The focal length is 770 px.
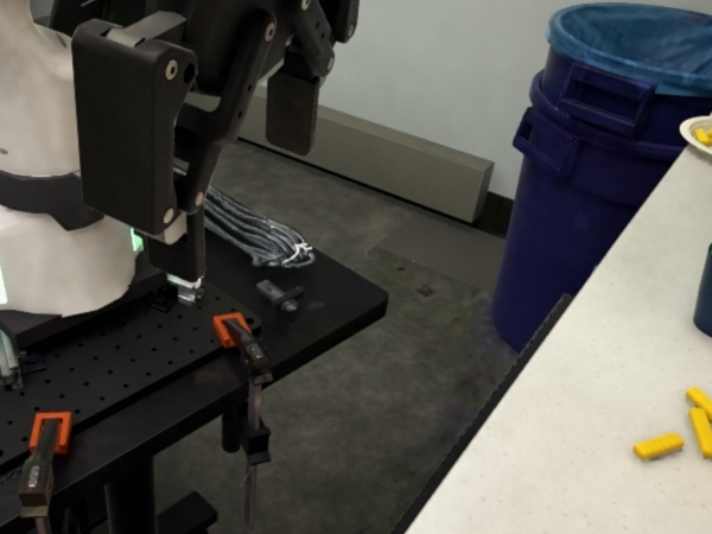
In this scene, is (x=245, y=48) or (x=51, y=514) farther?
(x=51, y=514)

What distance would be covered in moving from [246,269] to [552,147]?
3.815 feet

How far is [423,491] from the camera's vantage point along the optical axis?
0.668 meters

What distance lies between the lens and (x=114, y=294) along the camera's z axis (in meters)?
0.728

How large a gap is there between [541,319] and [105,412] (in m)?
1.565

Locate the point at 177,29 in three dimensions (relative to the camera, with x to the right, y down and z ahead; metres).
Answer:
(-0.051, -0.067, 0.215)

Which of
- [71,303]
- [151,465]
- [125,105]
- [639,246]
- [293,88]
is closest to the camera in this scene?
[125,105]

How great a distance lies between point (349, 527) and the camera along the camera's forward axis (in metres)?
1.602

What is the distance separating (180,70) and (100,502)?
1292mm

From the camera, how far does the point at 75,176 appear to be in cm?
64.6

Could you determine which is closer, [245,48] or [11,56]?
[245,48]

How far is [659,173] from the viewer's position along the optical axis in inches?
68.37

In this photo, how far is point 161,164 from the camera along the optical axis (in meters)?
0.216

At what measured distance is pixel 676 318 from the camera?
823 mm

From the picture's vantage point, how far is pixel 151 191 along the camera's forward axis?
218 millimetres

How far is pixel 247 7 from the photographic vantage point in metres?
0.235

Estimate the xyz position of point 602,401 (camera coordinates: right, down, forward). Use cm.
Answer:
(21.7, 12.0, 69.9)

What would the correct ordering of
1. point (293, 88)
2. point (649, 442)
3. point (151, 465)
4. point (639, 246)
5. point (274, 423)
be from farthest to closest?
point (274, 423) > point (639, 246) > point (151, 465) > point (649, 442) > point (293, 88)

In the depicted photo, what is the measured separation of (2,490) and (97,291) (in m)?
0.204

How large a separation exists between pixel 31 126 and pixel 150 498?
0.489 meters

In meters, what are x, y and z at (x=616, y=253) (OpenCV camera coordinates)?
(0.299, -0.015, 0.921)

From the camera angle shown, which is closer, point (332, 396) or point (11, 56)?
point (11, 56)

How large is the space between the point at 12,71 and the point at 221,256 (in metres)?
0.369
